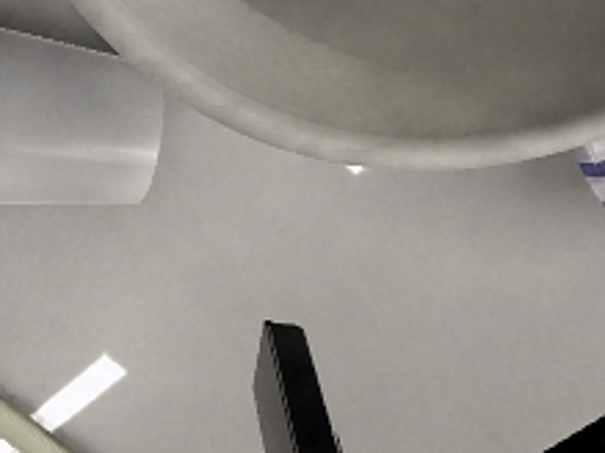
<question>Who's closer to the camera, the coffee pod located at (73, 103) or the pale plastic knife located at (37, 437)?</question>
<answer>Going with the coffee pod.</answer>
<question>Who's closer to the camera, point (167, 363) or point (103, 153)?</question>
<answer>Going with point (103, 153).</answer>
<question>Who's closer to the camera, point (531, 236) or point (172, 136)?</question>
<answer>Going with point (172, 136).</answer>
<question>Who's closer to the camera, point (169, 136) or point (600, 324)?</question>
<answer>Going with point (169, 136).</answer>
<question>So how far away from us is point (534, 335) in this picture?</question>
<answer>The depth is 25.2 centimetres.</answer>
